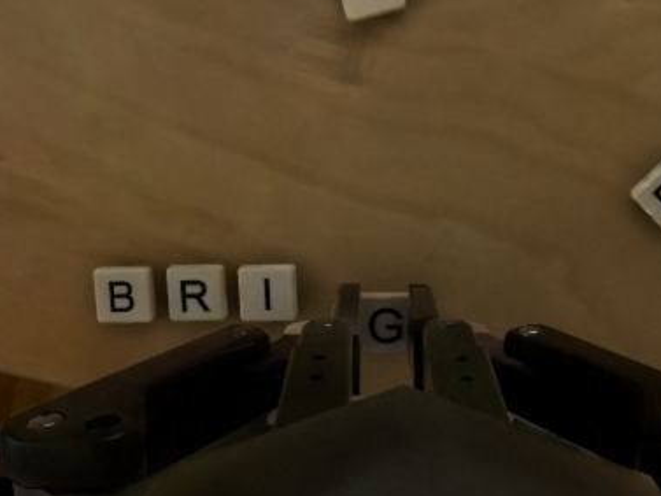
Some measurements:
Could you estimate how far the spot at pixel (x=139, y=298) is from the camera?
~8.9 inches
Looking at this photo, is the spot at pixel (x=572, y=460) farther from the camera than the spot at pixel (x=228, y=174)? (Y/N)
N
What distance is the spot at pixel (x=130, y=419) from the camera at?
~4.4 inches
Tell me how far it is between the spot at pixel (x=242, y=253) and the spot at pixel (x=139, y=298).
~1.5 inches
